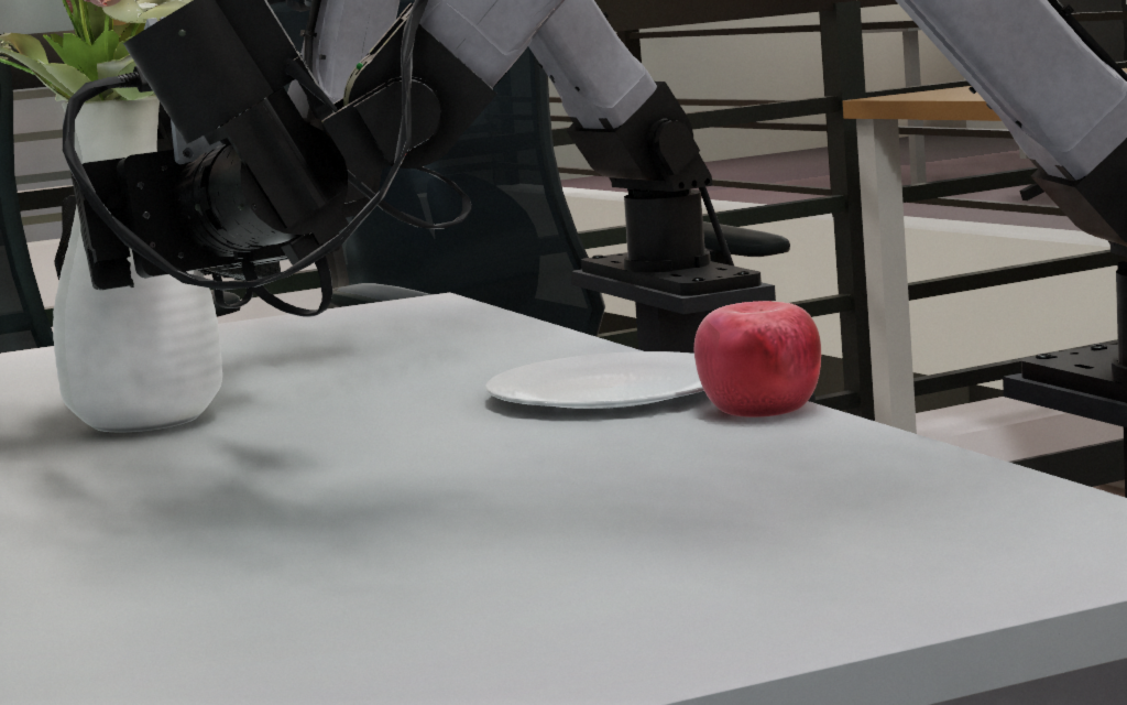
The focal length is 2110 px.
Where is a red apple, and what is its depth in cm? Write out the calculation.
Position in the image: (778, 367)
Endpoints: (694, 359), (820, 359)
Apparent size = 820 − 694 = 126 px
Actual size ≈ 7.2 cm
Distance = focal length × actual size ÷ apparent size = 2110 × 7.2 ÷ 126 = 120.6 cm
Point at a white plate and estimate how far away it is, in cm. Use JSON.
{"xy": [630, 383], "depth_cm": 131.8}
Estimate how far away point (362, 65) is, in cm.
104.7
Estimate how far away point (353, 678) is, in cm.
80.6
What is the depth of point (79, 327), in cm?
127.6
